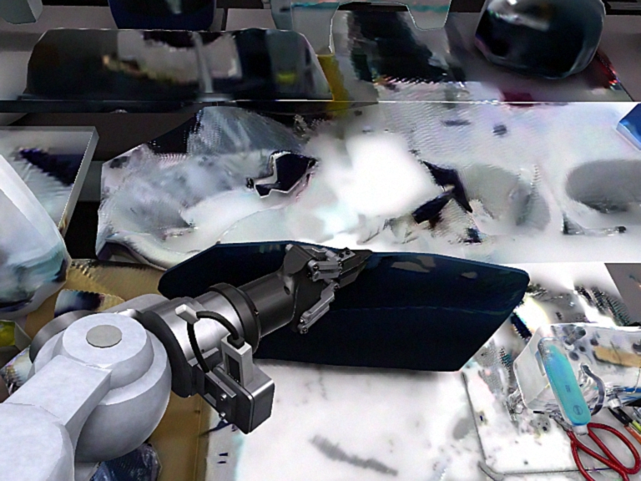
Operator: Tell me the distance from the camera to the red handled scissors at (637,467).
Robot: 71.8 centimetres
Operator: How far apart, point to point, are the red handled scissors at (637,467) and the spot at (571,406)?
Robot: 29.9 centimetres
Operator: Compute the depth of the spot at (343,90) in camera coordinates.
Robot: 129.8 centimetres
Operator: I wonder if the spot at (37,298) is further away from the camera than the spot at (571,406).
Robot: yes
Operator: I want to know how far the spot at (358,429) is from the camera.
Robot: 74.2 centimetres
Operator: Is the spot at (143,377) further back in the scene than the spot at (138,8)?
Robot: no
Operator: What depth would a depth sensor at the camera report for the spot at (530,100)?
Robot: 130.9 centimetres
